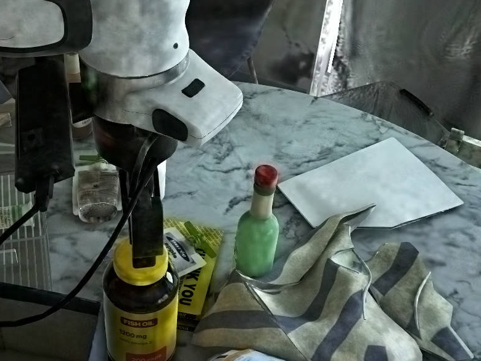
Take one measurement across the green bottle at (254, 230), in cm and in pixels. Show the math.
True span ≈ 4.8 cm
Endpoints: (236, 227), (278, 234)
Apparent span = √((278 - 236)² + (234 - 227)²) = 43 px
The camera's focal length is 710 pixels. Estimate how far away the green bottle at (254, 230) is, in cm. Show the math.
Depth = focal length · true span / apparent span = 710 · 4.8 / 43 = 79.3 cm
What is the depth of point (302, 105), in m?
1.174
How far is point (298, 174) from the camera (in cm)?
104.4
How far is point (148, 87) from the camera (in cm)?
53.1
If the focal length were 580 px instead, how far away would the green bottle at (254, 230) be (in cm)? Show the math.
Depth = focal length · true span / apparent span = 580 · 4.8 / 43 = 64.7 cm
